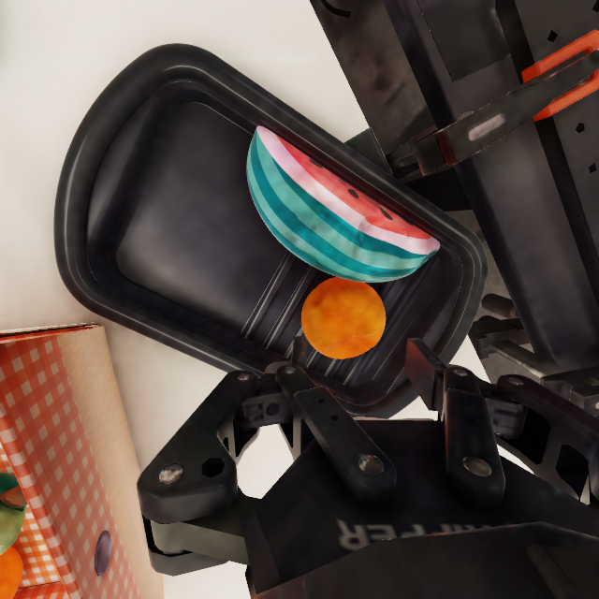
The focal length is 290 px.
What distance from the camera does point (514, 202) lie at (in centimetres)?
19.1

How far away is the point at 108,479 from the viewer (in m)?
0.172

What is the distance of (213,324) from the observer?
20.6cm

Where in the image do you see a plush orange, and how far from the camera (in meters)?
(349, 327), 0.174 meters

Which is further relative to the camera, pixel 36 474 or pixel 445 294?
pixel 445 294

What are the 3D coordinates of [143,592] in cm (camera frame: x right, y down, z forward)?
(-10.1, 19.1, 19.2)

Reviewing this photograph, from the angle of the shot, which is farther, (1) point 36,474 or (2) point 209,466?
(1) point 36,474

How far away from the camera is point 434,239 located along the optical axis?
0.185 metres

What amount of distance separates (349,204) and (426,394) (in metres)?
0.100

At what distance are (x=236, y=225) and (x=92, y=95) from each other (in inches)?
4.19

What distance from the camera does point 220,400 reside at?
0.103m

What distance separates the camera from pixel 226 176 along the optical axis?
0.184 m

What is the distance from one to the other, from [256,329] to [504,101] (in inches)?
7.21

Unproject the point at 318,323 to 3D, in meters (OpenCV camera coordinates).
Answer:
(0.012, 0.015, 0.180)

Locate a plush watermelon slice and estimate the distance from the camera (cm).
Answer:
[311, 209], 14.9 cm

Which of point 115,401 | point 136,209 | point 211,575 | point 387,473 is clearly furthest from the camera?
point 211,575

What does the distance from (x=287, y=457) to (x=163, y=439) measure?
0.325ft

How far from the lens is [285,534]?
0.203 feet

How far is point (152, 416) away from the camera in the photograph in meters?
0.222
